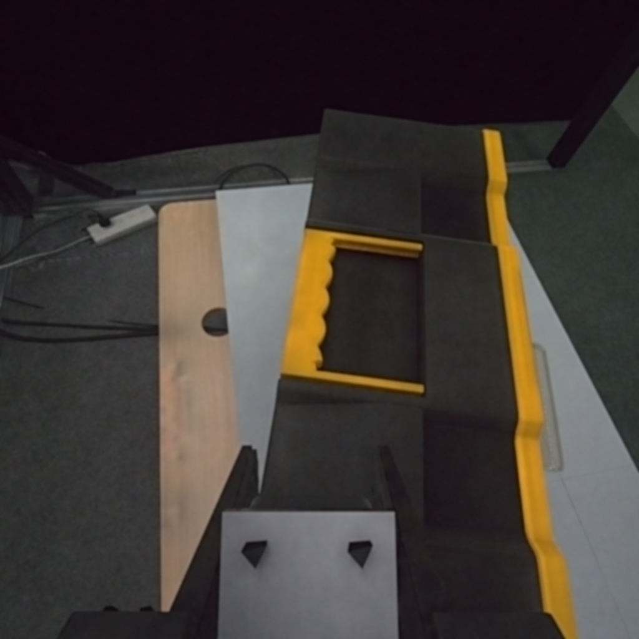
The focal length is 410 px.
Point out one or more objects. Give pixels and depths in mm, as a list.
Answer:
- white power strip [143,215]: 1453 mm

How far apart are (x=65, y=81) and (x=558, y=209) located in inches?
71.41

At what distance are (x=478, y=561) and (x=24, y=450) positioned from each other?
1246 millimetres

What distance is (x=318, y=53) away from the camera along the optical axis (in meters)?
1.425

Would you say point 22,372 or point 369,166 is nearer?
point 369,166

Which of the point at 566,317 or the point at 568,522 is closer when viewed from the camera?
the point at 568,522

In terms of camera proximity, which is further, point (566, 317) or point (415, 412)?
point (566, 317)

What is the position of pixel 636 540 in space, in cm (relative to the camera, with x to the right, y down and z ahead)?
(38.0, 26.5, 49.7)

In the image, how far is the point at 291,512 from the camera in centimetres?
6.5

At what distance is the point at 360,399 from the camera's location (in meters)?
0.230

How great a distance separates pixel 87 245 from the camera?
1408 millimetres

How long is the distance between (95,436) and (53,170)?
855 mm

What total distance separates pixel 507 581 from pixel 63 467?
1.180 meters

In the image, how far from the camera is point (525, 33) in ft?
5.018

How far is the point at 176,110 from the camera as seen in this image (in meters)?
1.477

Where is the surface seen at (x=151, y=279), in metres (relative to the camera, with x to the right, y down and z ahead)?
(-0.550, -0.130, 1.361)

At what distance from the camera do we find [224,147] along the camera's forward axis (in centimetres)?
169.1

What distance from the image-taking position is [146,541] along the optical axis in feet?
3.291
